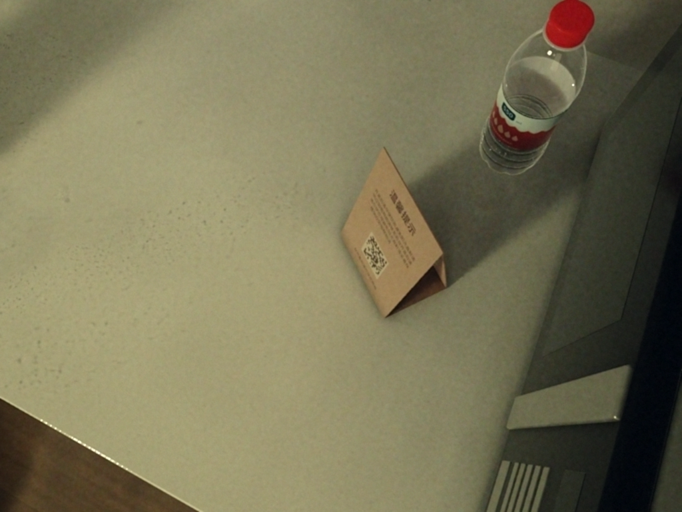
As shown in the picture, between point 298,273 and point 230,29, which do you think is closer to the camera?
point 298,273

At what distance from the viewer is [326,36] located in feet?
2.24

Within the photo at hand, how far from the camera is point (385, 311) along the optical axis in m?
0.57

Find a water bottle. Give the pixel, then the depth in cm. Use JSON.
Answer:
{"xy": [513, 143], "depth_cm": 55.4}

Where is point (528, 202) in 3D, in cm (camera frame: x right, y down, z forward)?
(19.5, -5.6, 60.9)

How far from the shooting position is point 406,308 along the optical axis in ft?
1.91

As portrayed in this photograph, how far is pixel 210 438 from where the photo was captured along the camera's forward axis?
55.2 centimetres

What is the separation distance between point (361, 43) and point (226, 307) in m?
0.34

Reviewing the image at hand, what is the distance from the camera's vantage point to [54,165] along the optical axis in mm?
647

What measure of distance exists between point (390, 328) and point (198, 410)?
200 millimetres

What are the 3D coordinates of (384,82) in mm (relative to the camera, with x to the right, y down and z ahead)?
(49, -195, 660)

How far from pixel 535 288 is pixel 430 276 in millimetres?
104

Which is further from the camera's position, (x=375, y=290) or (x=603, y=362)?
(x=375, y=290)

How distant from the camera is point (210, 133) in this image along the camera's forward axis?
0.65 metres

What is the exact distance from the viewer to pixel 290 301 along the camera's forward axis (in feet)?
1.93

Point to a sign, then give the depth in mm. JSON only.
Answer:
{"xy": [395, 258], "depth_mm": 512}

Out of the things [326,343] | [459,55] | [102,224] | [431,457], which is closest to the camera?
[431,457]

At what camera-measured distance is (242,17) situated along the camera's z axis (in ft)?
2.28

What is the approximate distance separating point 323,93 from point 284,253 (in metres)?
0.19
